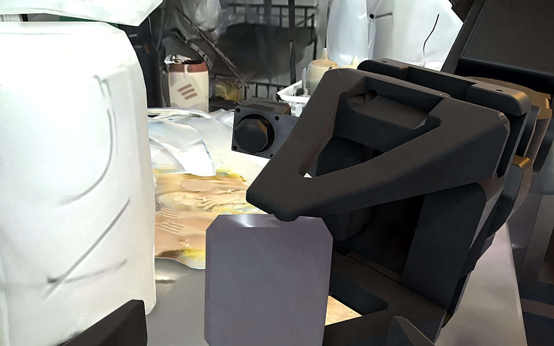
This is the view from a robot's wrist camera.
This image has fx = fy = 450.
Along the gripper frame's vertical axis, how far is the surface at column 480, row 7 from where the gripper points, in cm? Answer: up: 4.8cm
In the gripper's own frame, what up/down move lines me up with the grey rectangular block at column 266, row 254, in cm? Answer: up: 1.3cm
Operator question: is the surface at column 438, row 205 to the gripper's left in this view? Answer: no
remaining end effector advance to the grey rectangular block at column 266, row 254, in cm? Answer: 1.2cm
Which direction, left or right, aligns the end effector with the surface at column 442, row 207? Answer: right
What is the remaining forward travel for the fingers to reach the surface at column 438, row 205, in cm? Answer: 6.1cm
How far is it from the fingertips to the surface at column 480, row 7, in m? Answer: 0.335m
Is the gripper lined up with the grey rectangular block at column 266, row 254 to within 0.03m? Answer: yes
